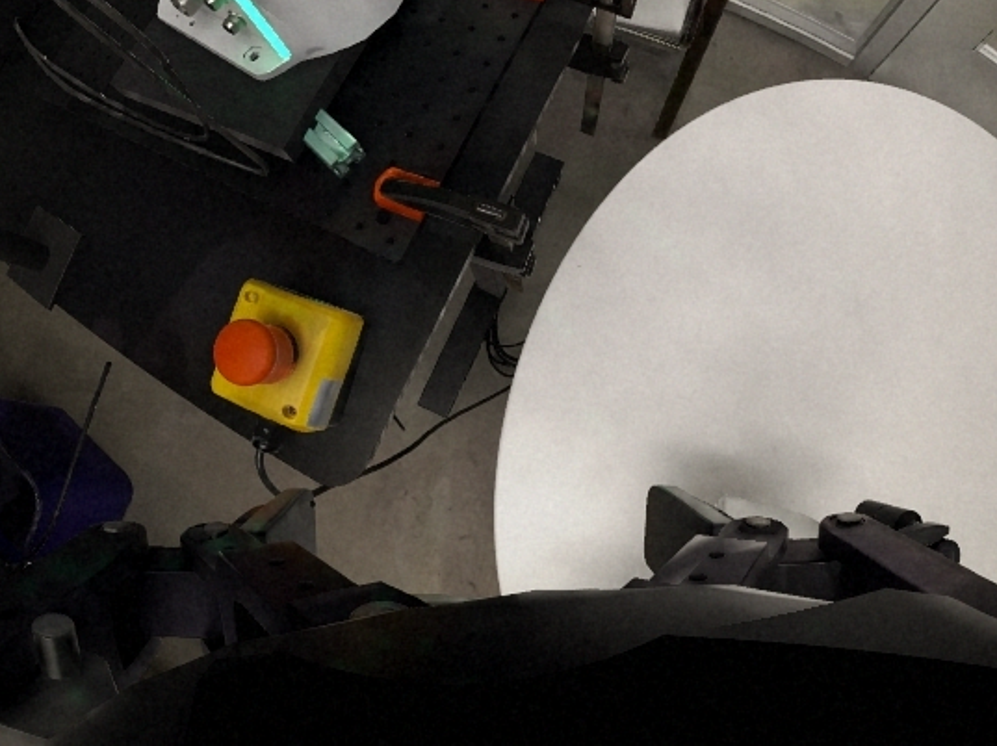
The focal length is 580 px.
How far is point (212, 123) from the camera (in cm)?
31.3
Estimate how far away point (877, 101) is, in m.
0.53
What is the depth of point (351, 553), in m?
1.18
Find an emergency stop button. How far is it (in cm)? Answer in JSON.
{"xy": [242, 346], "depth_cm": 29.5}
